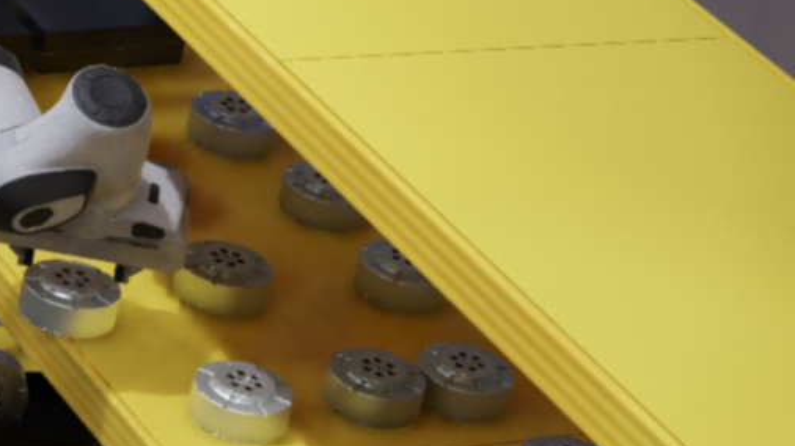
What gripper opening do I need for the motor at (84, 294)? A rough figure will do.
0.1 m or so.
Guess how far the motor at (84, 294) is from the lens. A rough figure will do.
The camera is 3.5 m from the motor at (84, 294).
